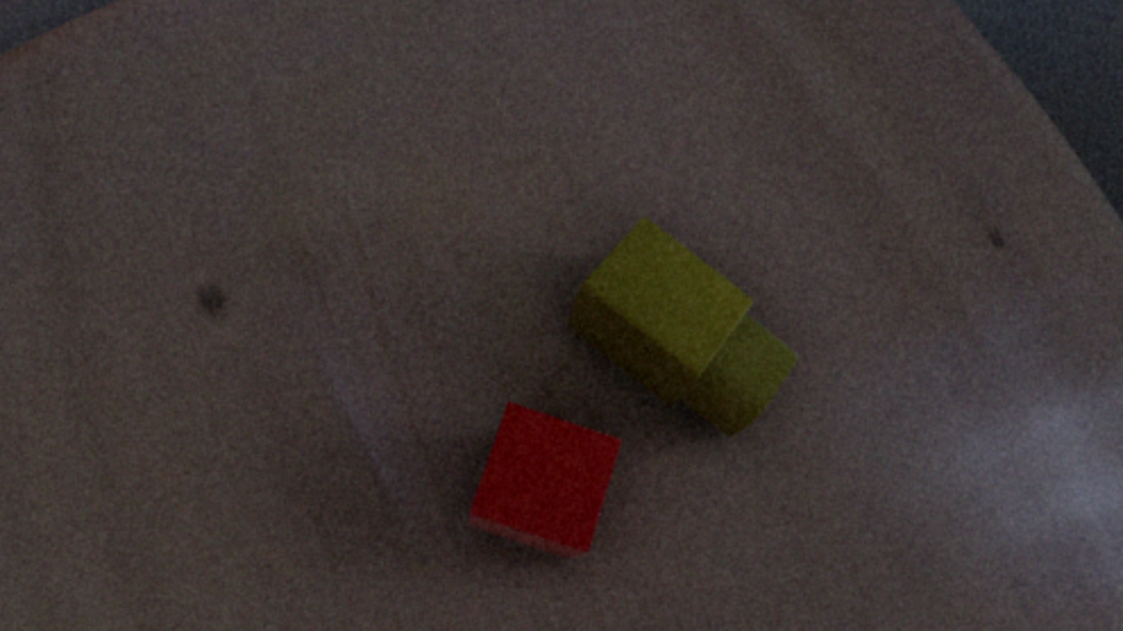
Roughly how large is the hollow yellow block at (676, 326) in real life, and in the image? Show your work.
Real size ≈ 6.1 cm
Edge pixels: (599, 265), (770, 400)
Size in pixels = √((770 - 599)² + (400 - 265)²) = 218 px
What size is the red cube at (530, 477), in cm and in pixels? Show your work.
Real size ≈ 3.0 cm
Edge pixels: (486, 463), (603, 501)
Size in pixels = √((603 - 486)² + (501 - 463)²) = 123 px
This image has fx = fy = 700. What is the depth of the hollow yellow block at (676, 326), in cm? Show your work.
Distance from the camera = focal length · real size / size in pixels = 700 · 6.1 / 218 = 19.6 cm
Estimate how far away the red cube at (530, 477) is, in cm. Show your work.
Distance from the camera = focal length · real size / size in pixels = 700 · 3.0 / 123 = 17.1 cm
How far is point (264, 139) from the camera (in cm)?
22.7
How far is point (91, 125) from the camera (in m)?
0.217
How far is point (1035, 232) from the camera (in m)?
0.277
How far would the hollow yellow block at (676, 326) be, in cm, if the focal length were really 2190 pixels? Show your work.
Distance from the camera = focal length · real size / size in pixels = 2190 · 6.1 / 218 = 61.3 cm
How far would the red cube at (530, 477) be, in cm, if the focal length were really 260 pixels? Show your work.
Distance from the camera = focal length · real size / size in pixels = 260 · 3.0 / 123 = 6.3 cm
